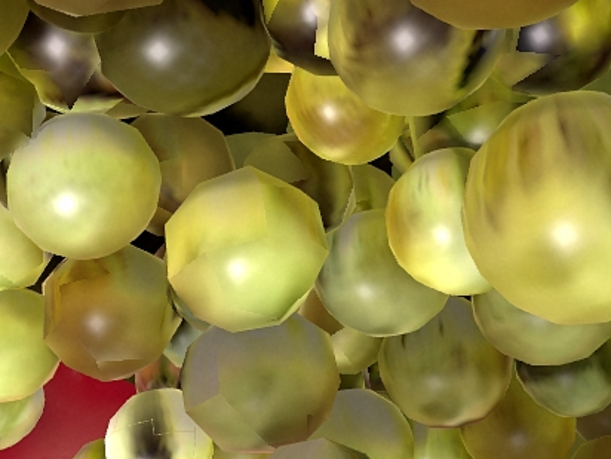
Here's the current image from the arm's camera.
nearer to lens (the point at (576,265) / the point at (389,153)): The point at (576,265).
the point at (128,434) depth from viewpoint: 18.6 centimetres.
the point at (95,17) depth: 12.3 centimetres.
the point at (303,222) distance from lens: 13.6 centimetres.
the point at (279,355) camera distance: 15.1 centimetres.
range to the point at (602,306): 9.9 centimetres.
